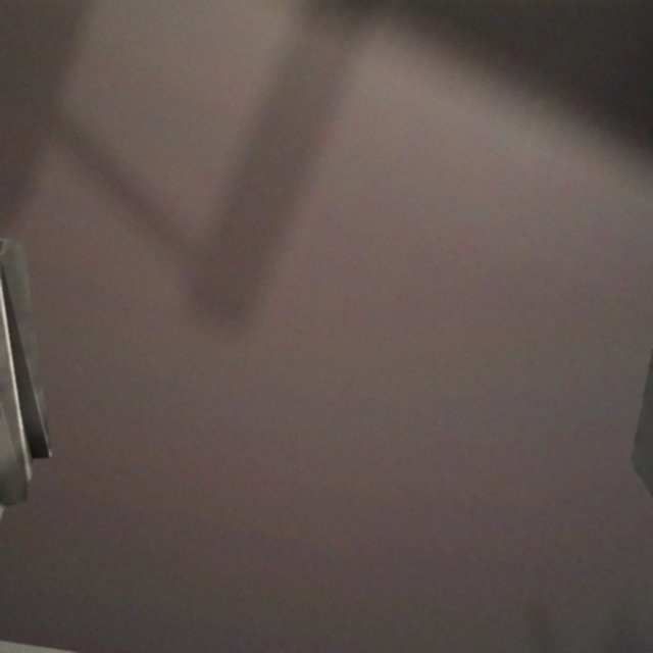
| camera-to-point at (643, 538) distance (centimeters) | 85.8 |
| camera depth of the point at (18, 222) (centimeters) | 59.1 |
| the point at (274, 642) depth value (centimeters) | 75.2 |
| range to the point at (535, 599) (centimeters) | 83.4 |
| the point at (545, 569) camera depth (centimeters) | 82.8 |
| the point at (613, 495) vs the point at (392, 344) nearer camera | point at (392, 344) |
